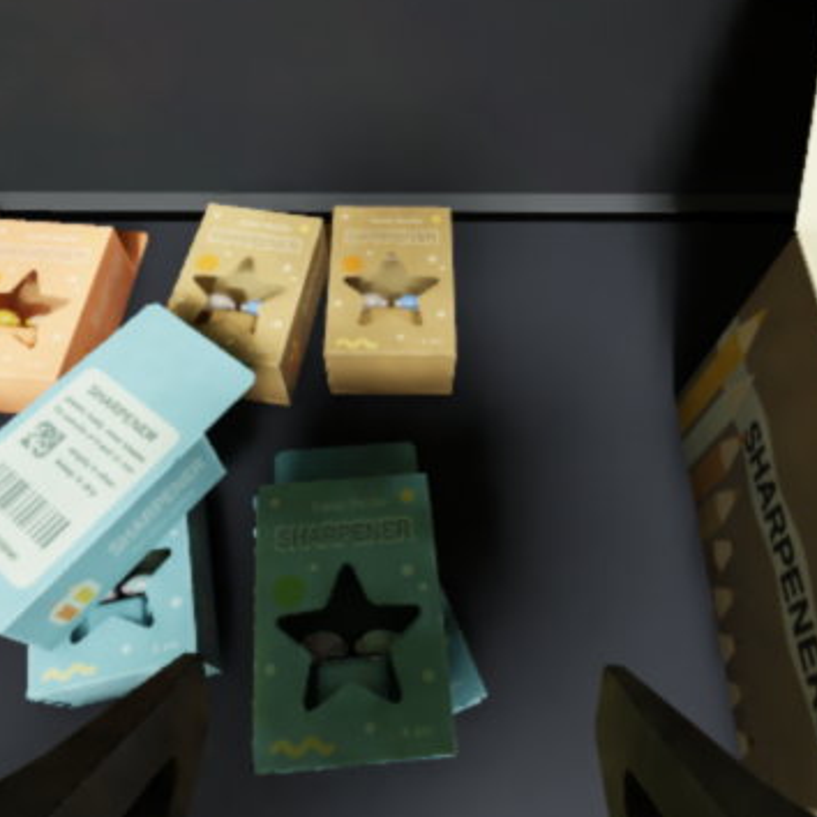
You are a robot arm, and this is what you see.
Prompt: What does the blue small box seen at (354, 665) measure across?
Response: 5.1 cm

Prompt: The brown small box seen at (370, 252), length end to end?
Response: 8.1 cm

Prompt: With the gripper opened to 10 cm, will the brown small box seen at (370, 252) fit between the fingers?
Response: Yes

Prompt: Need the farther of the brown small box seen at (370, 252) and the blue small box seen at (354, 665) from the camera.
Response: The brown small box

